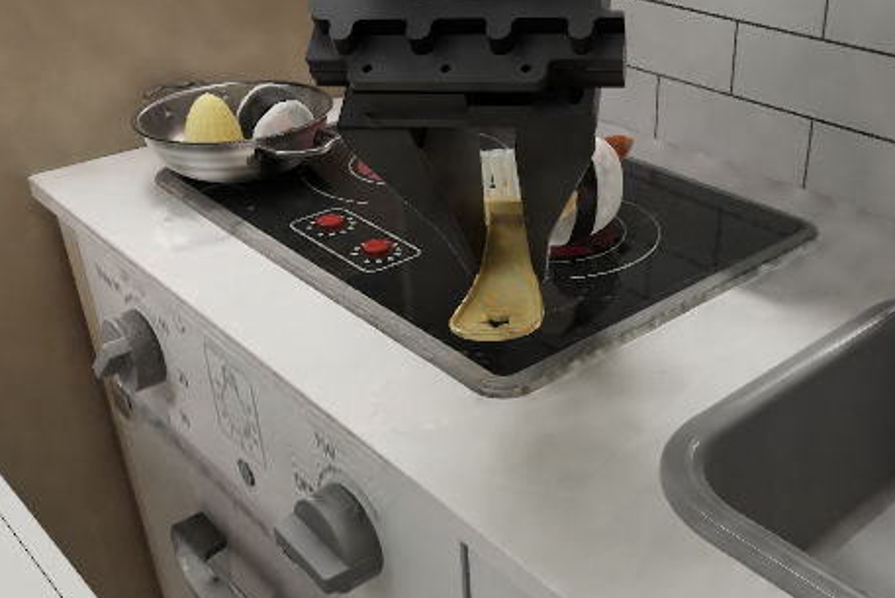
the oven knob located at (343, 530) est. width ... 0.039 m.
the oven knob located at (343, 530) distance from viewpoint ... 0.351 m.
